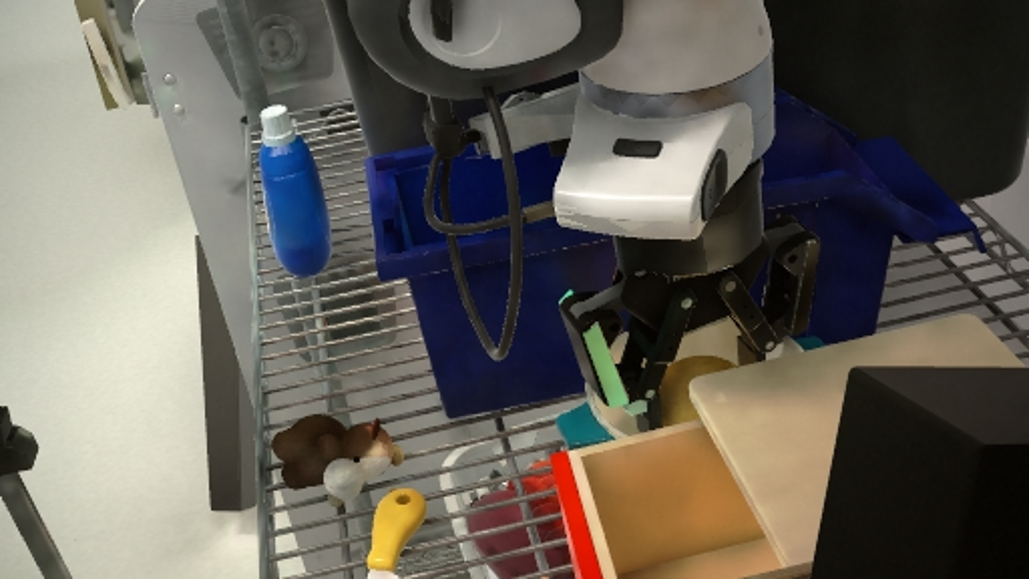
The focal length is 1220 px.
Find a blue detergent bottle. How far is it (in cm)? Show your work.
Pixel: (300, 256)
Opposite edges: (283, 147), (309, 277)
Size in the image = √((309 - 283)² + (277 - 147)²) = 133 px
Physical size ≈ 10.2 cm
Distance = focal length · physical size / size in the image = 1220 · 10.2 / 133 = 93.6 cm
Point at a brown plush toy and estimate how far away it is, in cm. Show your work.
Pixel: (350, 461)
Opposite edges: (310, 414), (359, 492)
Size in the image = √((359 - 310)² + (492 - 414)²) = 92 px
Physical size ≈ 5.4 cm
Distance = focal length · physical size / size in the image = 1220 · 5.4 / 92 = 71.6 cm
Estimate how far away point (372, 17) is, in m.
0.49
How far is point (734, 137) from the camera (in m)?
0.53
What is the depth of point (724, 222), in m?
0.57
